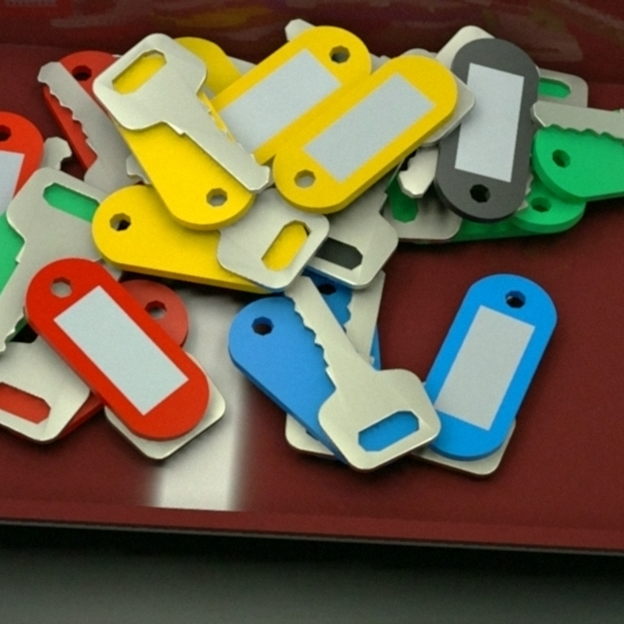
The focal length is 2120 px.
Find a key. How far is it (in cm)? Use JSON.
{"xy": [305, 357], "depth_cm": 47.4}
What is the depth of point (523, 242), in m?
0.506
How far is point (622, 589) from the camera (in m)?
0.464
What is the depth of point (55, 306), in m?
0.471
